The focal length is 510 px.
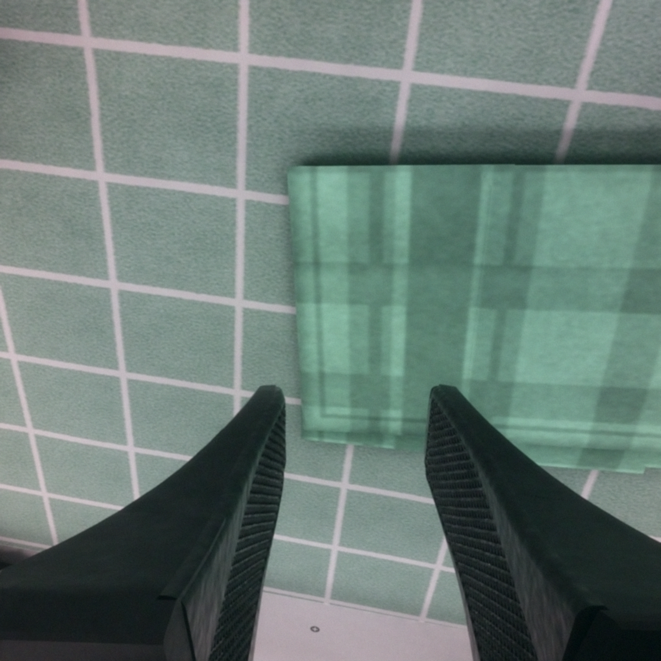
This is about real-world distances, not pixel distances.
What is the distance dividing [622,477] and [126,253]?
8.01 inches

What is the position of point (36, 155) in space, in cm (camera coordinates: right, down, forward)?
(-9.7, -5.8, 17.0)

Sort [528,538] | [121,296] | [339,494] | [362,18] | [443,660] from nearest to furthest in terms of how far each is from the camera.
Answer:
[528,538]
[362,18]
[121,296]
[339,494]
[443,660]

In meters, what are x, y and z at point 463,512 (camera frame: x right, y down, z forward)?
(0.025, 0.034, 0.095)

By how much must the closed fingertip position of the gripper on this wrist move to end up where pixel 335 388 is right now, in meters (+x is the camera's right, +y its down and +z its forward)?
(-0.006, 0.000, 0.058)

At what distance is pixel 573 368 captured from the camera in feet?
0.534

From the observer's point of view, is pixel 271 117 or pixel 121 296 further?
pixel 121 296

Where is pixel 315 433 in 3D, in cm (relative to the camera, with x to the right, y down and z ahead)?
(-0.6, 3.9, 19.4)

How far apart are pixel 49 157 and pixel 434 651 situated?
285 millimetres

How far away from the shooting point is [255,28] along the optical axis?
145mm

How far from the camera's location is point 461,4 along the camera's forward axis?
135 mm

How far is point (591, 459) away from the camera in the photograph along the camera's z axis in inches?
7.19

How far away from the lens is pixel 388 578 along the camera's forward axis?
0.790 ft

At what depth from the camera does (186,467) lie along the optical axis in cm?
8.2

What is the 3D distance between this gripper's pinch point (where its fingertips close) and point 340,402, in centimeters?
6.1

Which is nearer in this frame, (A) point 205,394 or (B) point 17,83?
(B) point 17,83

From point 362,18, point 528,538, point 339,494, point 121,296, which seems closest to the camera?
point 528,538

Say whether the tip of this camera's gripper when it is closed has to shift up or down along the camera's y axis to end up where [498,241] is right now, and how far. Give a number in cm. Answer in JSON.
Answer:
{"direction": "up", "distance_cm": 4.6}

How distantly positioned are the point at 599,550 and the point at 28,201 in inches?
7.62

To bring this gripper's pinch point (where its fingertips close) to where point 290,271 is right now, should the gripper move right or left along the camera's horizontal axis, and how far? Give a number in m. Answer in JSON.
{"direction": "left", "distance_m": 0.022}

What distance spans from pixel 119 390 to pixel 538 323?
162mm

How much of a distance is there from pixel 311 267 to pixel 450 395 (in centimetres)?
6.8

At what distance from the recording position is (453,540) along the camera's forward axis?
10.1 cm

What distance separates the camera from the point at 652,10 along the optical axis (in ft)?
0.426

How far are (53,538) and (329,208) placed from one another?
229mm

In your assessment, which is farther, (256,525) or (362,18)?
(362,18)

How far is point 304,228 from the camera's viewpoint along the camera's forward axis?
15.4 centimetres
